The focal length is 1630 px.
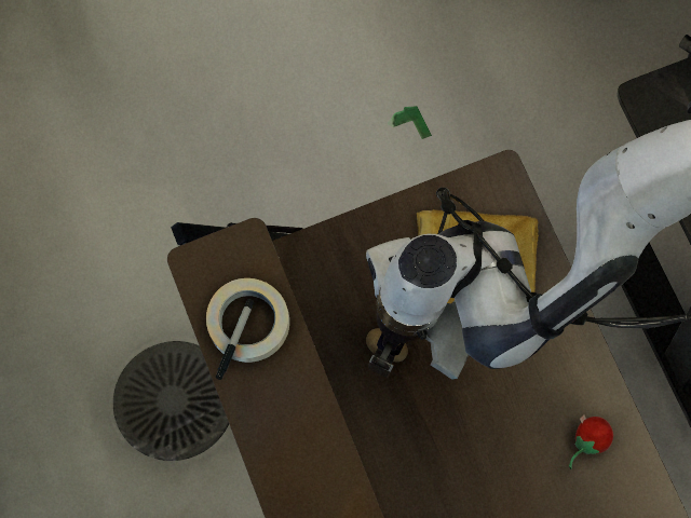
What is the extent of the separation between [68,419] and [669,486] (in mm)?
1255

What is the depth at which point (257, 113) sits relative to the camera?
10.646 feet

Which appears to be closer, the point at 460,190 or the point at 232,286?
the point at 232,286

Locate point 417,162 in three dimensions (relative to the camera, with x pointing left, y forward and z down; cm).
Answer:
(-14.1, 319.8, -19.0)

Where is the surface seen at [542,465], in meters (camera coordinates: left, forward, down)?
(-0.277, 2.290, 0.291)

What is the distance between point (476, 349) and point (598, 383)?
35.8 centimetres

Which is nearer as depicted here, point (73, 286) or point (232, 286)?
point (232, 286)

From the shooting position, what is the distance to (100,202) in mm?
3199

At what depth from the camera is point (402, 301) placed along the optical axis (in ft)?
6.70

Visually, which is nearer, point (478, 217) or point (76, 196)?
point (478, 217)

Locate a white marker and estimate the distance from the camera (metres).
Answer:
[234,336], 2.196 metres

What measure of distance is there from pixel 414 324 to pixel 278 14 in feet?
4.46

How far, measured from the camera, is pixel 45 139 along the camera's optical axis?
324.6cm

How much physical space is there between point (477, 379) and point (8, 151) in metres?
1.31

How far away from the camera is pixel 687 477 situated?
2.98m

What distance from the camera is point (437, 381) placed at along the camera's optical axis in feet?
7.65

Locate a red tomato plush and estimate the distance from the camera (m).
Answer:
(591, 437), 2.252 m

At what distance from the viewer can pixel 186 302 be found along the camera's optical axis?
224.9 cm

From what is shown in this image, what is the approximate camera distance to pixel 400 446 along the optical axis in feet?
7.57
